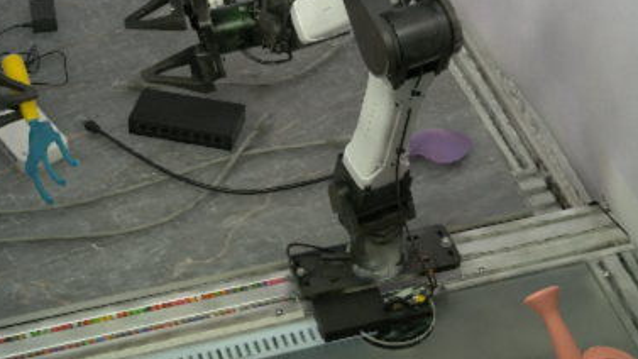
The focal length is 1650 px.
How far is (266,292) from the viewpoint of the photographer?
77.42 inches

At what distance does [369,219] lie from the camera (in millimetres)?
1911

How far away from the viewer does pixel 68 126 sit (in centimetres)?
217.7

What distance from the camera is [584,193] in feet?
7.092

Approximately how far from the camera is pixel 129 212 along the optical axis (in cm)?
205.8

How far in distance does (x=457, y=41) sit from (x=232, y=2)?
1.361 feet

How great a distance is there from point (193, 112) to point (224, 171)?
10.7 cm

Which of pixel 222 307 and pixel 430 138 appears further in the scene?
pixel 430 138

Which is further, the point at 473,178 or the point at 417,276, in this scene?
the point at 473,178

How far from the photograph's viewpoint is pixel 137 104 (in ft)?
7.128

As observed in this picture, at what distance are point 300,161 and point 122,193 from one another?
0.233 meters

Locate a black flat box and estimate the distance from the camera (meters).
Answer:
(185, 121), 2.149 meters

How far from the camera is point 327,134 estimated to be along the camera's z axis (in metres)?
2.173

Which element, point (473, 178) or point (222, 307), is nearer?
point (222, 307)

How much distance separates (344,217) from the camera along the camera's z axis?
1.902 m

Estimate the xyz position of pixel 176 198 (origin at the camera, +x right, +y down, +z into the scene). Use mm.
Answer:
(-179, 24, 2077)

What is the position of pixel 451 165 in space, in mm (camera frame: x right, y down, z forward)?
(171, -19, 2132)

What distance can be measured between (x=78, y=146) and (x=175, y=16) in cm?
30.6
